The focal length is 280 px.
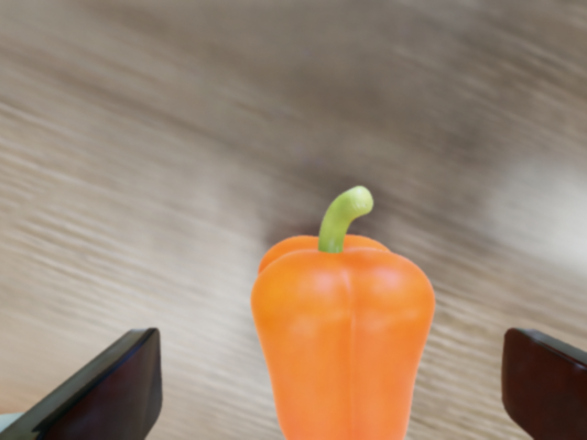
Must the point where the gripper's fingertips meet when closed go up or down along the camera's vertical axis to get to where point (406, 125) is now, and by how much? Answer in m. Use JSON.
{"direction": "up", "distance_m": 0.069}

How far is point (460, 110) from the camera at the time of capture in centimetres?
9.7

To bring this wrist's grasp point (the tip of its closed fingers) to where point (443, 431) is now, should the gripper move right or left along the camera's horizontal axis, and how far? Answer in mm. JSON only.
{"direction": "right", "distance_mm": 50}

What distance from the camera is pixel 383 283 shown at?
2.41 inches

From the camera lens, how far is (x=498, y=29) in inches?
3.71

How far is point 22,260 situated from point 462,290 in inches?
6.43

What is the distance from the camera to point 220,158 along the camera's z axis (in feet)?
0.316

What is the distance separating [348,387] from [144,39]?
4.77 inches

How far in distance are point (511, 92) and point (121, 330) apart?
163 millimetres

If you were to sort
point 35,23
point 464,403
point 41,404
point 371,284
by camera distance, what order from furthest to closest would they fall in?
1. point 464,403
2. point 35,23
3. point 371,284
4. point 41,404

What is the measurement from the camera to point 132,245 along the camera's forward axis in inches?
3.89

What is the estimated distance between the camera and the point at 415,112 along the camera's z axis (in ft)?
0.317

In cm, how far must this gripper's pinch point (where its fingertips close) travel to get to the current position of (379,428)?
2.4

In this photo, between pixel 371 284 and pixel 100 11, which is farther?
pixel 100 11

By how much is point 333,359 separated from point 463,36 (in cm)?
10.7

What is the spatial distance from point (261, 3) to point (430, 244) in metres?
0.100

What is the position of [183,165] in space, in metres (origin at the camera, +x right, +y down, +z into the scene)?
(-0.039, -0.019, 0.096)

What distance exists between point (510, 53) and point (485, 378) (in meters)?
0.117

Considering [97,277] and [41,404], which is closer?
[41,404]

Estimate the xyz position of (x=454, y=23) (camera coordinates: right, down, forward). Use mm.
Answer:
(52, -64, 94)

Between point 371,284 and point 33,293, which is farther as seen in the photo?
point 33,293

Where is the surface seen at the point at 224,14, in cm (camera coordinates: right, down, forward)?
(-2.3, -6.8, 9.1)

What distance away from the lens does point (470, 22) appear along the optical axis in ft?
0.307

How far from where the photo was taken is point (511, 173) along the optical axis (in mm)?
100

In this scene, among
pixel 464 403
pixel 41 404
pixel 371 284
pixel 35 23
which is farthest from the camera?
pixel 464 403

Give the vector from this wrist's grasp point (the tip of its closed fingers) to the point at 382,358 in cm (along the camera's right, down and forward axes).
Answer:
(1.1, -0.7, -2.2)

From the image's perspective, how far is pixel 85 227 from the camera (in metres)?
0.097
